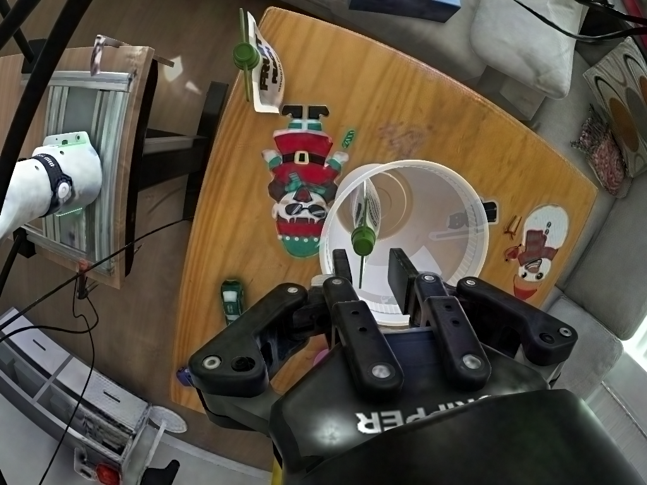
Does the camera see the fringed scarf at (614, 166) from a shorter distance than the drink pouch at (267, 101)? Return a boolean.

False

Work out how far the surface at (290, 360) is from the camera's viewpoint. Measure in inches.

15.5

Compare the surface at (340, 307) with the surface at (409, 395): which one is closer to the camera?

surface at (409, 395)

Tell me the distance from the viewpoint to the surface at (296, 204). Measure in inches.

12.5

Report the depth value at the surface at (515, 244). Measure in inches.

13.2

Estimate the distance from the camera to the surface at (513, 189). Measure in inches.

12.2

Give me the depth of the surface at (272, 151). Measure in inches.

11.7

